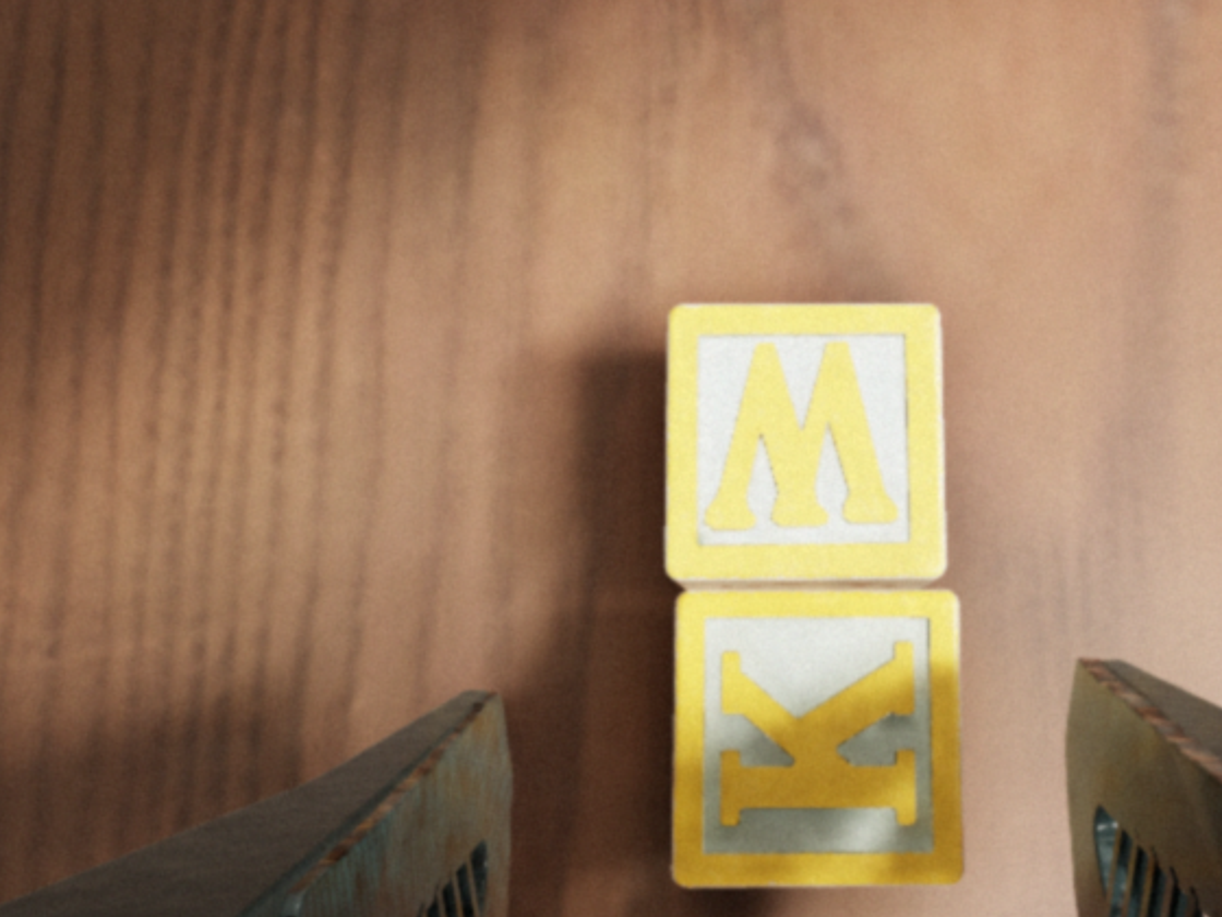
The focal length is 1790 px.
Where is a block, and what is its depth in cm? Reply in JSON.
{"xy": [806, 739], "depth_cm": 18.3}
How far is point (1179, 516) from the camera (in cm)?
21.9
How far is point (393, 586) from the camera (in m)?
0.216
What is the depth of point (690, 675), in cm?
18.5
